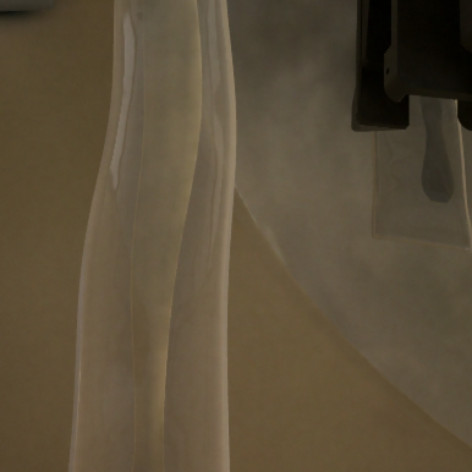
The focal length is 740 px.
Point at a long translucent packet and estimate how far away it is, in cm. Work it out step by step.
Location: (157, 232)
Endpoints: (86, 226), (230, 229)
Apparent span = sqrt((230 - 86)^2 + (229 - 226)^2) = 144 px
Physical span ≈ 3.0 cm
Distance = focal length * physical span / apparent span = 740 * 3.0 / 144 = 15.4 cm
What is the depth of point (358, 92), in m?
0.29
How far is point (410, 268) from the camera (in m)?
0.34
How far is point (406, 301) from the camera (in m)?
0.32
